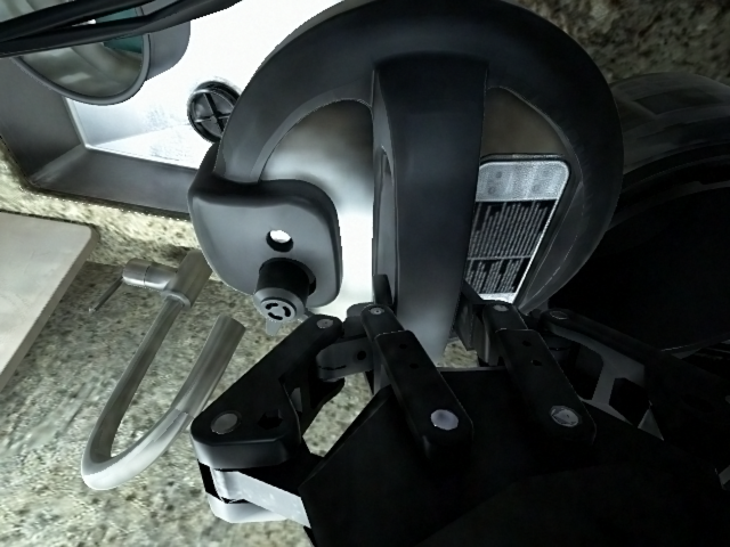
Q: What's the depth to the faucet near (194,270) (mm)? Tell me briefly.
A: Maybe 540 mm.
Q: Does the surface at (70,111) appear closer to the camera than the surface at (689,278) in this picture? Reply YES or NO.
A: NO
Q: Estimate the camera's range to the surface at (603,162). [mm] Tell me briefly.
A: About 155 mm from the camera.
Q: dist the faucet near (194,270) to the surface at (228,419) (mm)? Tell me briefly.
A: Around 523 mm.
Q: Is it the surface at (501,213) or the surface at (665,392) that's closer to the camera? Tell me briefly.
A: It's the surface at (665,392).
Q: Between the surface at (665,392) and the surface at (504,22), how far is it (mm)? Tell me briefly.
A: The distance is about 130 mm.
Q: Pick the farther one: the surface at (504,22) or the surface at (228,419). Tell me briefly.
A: The surface at (504,22) is the more distant one.
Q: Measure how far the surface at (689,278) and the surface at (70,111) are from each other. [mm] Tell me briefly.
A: approx 922 mm
